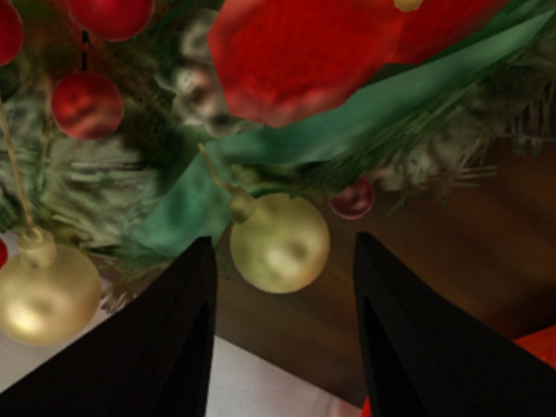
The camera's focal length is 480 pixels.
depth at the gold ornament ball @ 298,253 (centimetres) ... 10.6
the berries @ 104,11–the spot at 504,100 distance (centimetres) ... 9.7
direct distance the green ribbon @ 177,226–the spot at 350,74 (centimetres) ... 5.2
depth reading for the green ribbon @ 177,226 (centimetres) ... 10.7
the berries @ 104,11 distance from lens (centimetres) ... 7.3
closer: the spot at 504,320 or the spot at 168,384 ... spot at 168,384
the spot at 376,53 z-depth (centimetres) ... 7.7
